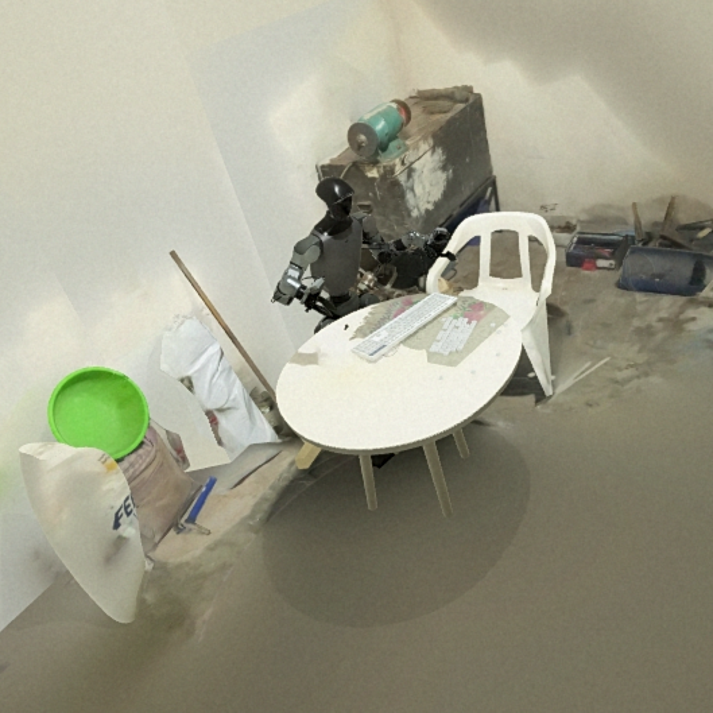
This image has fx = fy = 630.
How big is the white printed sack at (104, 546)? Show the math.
True span ≈ 74.4 cm
Edges: (52, 442), (137, 611)
Span in the image = √((137 − 52)² + (611 − 442)²) = 189 px
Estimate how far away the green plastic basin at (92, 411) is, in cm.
242.7
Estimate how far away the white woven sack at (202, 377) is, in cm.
283.7
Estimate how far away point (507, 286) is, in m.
3.11
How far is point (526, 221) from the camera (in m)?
2.97
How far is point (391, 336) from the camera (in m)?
2.30
